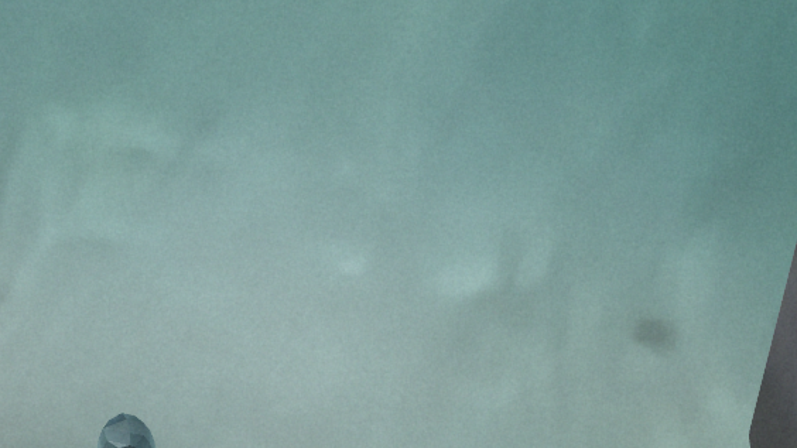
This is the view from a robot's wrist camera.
The sideways correction needed to align the end effector with the surface at (433, 157) is 4 cm right.
Projected onto the approach axis, the distance from the fingertips to the surface at (433, 157) comes to 26 cm.
To bring the tool in line with the surface at (239, 150), nudge it left.
